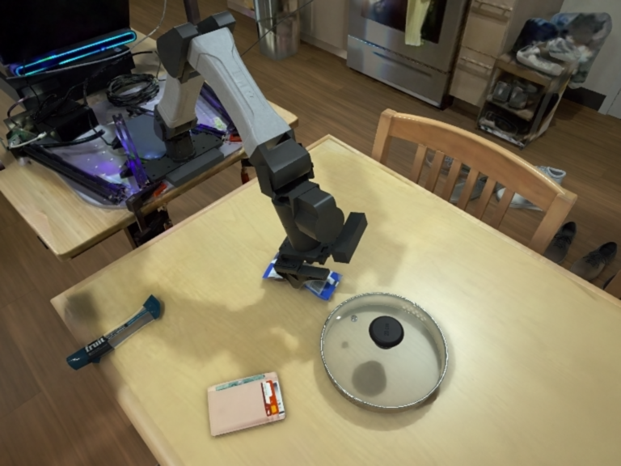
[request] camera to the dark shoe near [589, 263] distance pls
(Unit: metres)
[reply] 1.759 meters
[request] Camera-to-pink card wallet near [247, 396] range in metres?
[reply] 0.669 meters
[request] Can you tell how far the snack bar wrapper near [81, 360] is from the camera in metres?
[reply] 0.714 meters
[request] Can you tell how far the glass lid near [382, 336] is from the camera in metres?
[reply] 0.660 meters
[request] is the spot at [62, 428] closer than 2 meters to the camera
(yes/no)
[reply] Yes
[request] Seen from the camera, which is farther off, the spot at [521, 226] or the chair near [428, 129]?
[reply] The spot at [521, 226]
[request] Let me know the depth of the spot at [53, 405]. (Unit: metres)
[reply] 1.449 meters
